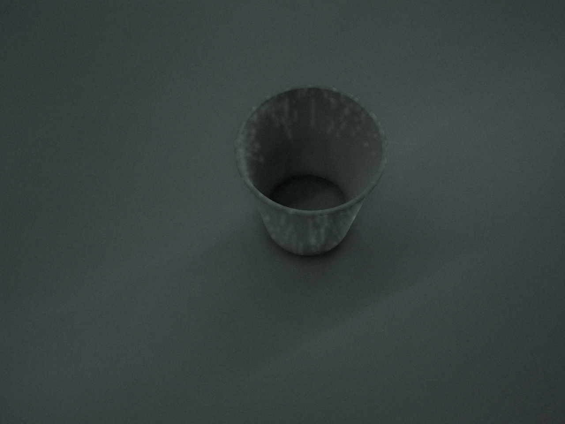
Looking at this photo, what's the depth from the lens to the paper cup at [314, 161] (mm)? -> 329mm
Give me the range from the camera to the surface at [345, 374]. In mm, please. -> 296mm
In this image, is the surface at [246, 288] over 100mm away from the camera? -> Yes
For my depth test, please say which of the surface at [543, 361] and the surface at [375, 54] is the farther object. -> The surface at [375, 54]
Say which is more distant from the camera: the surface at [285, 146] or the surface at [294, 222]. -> The surface at [285, 146]
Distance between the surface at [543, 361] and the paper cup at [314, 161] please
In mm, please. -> 169mm
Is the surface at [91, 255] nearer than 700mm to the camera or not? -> Yes
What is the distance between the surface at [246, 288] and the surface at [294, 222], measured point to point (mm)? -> 71mm
